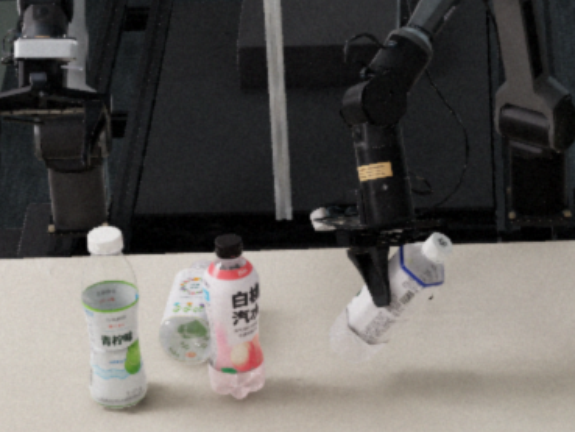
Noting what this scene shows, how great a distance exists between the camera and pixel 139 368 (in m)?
3.35

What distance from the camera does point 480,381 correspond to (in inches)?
133.06

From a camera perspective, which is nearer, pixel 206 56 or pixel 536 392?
pixel 536 392

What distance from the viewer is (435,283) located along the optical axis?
10.733 feet

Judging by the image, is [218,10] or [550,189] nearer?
[550,189]

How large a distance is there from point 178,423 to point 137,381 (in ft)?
0.24

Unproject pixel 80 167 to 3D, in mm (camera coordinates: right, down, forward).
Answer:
(-266, -62, 3649)

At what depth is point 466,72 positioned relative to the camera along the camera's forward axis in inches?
162.52

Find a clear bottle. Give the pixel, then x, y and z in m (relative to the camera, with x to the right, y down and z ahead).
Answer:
(410,287), at (0.142, 0.083, 3.270)

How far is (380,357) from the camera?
3436 mm

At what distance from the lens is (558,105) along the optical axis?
357.2 centimetres

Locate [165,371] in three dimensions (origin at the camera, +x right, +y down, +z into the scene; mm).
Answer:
(-147, 188, 3432)

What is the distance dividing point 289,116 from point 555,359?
76.5 centimetres

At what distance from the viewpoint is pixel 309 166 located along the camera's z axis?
3.90 metres

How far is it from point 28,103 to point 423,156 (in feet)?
2.32

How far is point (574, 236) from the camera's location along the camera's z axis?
373.2 centimetres

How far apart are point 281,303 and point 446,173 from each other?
0.41 m

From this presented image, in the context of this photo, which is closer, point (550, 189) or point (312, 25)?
point (550, 189)
